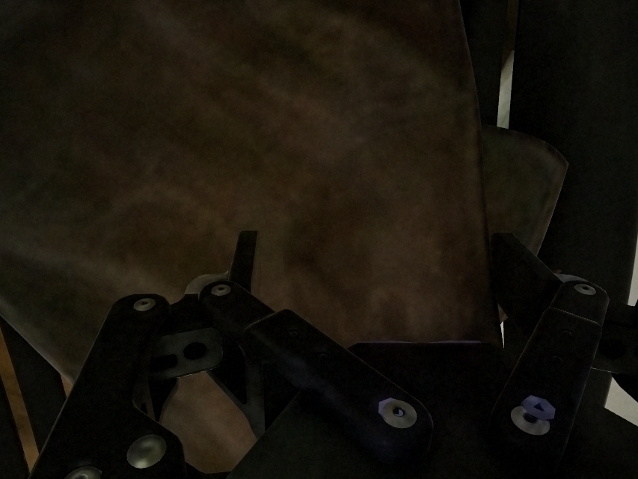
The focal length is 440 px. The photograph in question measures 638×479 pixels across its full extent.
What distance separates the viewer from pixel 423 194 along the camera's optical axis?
0.471 feet

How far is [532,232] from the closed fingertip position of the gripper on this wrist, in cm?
9.2

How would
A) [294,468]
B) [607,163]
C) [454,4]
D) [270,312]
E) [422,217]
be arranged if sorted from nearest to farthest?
[294,468] < [270,312] < [422,217] < [454,4] < [607,163]

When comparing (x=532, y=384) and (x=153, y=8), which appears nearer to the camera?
(x=532, y=384)

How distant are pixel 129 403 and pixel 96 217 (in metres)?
0.131

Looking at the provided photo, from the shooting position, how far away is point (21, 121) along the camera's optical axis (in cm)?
17.7

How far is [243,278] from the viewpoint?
125 mm

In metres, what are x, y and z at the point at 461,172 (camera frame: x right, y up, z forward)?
(0.046, 0.022, 0.144)

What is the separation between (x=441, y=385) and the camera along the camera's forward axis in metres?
0.090

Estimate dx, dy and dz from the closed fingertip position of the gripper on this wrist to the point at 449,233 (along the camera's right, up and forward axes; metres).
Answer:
(0.021, 0.002, -0.037)

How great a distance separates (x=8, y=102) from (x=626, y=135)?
0.288 m

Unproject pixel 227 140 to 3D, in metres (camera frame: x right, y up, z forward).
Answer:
(-0.038, 0.041, 0.183)

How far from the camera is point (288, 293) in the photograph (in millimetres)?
171

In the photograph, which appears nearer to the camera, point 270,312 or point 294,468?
point 294,468

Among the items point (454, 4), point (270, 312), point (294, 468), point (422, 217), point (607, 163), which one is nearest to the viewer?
point (294, 468)

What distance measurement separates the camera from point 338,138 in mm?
169

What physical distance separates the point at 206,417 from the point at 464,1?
22.6 centimetres

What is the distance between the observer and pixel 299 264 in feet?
0.558

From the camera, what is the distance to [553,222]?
0.251m

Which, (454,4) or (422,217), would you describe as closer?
(422,217)

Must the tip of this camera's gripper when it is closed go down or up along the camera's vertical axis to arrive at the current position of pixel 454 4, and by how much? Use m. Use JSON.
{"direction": "up", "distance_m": 0.088}

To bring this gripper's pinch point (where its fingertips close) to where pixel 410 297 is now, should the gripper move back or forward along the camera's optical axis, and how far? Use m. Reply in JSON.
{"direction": "back", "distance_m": 0.034}

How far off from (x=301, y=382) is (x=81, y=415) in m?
0.040

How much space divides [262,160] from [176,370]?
9.6cm

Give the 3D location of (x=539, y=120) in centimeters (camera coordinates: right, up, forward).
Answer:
(11.7, 6.3, 23.5)

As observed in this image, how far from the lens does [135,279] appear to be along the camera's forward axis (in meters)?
0.182

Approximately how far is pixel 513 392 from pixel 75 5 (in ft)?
0.637
